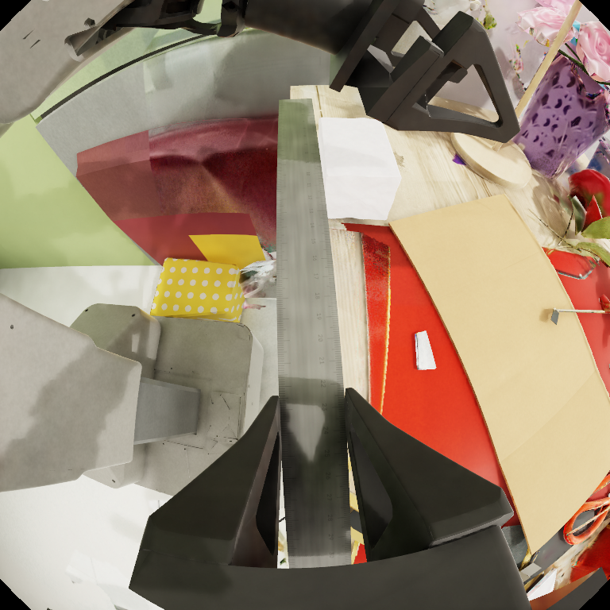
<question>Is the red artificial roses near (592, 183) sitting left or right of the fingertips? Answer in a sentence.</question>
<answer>The lateral correction needed for the red artificial roses near (592, 183) is to the right.</answer>
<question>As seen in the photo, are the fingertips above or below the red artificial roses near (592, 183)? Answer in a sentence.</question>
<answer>In the photo, the fingertips are below the red artificial roses near (592, 183).</answer>
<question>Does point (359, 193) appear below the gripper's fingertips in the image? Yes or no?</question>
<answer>No.</answer>
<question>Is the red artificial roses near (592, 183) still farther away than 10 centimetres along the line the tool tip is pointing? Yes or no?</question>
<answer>Yes</answer>
